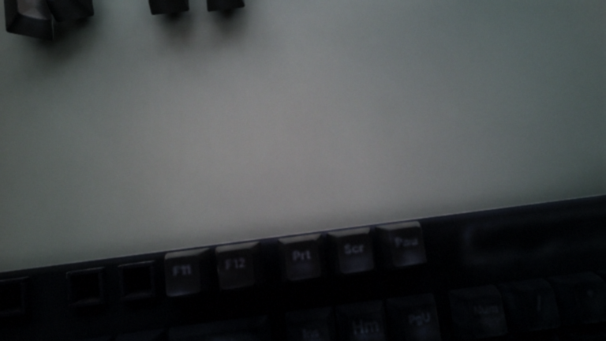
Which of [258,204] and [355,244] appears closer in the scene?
[355,244]

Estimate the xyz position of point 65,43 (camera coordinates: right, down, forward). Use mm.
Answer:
(-111, -59, 176)

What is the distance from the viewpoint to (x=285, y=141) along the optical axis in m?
0.171

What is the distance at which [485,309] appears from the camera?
132 mm

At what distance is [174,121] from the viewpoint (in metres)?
0.171

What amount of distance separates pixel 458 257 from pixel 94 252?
15.2 centimetres

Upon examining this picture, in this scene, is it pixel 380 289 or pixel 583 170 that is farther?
pixel 583 170

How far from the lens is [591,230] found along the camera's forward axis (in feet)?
0.484

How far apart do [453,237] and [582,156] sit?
0.264 feet

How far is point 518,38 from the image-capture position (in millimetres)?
179

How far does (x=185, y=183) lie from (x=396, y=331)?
0.106 meters

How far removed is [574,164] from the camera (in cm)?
17.1

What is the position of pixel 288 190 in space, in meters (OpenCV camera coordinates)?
(-0.007, 0.009, 0.168)

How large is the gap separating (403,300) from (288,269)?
4.4cm

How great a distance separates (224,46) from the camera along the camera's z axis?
176mm

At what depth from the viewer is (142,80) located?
174 millimetres

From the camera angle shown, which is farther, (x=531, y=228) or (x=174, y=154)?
(x=174, y=154)
